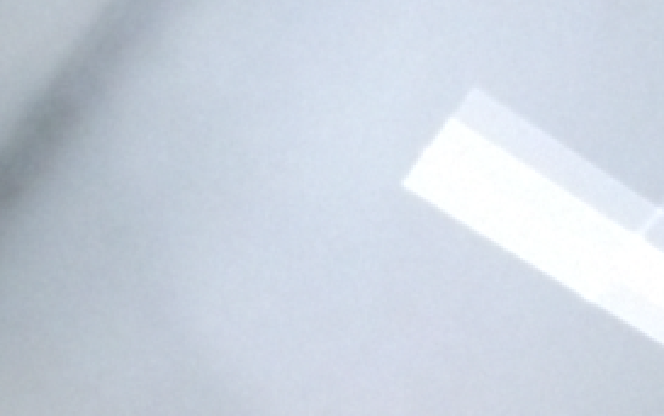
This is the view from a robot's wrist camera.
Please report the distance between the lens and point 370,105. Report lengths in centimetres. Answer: 10.4 cm.
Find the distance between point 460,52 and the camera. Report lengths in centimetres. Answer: 10.2 cm.
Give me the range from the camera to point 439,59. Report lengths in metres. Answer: 0.102 m.
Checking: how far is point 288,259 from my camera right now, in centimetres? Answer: 11.0 cm.
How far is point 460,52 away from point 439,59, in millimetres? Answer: 2 mm.
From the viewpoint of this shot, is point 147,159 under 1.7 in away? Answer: No.
